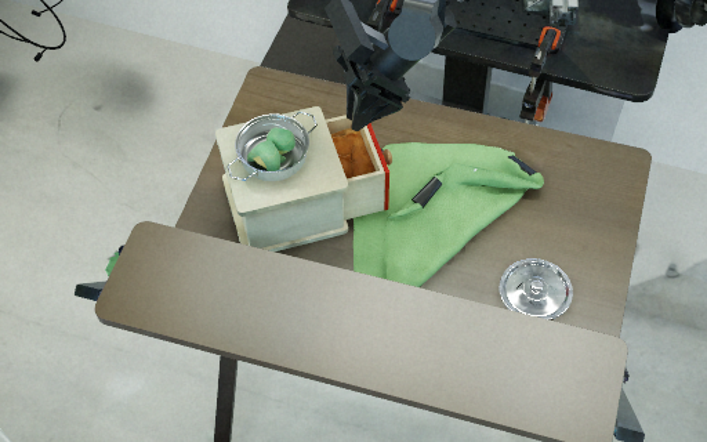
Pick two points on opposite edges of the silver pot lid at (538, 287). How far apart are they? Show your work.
Actual size ≈ 9.8 cm
Opposite edges: (501, 278), (572, 296)
Size in the image = √((572 − 501)² + (296 − 278)²) = 73 px
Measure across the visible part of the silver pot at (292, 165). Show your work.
Actual size ≈ 9.8 cm
Opposite edges: (234, 146), (308, 146)
Size in the image = 308 − 234 = 74 px
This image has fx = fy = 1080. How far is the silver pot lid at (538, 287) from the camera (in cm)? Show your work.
Depth = focal length × actual size / size in the image = 1080 × 9.8 / 73 = 145.0 cm
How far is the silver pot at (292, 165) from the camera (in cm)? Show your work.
Depth = focal length × actual size / size in the image = 1080 × 9.8 / 74 = 143.0 cm
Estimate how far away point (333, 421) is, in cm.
211.4
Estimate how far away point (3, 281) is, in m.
2.31
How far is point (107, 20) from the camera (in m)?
2.77
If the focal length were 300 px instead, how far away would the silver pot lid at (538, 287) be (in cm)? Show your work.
Depth = focal length × actual size / size in the image = 300 × 9.8 / 73 = 40.3 cm
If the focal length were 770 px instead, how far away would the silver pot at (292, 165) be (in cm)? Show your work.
Depth = focal length × actual size / size in the image = 770 × 9.8 / 74 = 102.0 cm
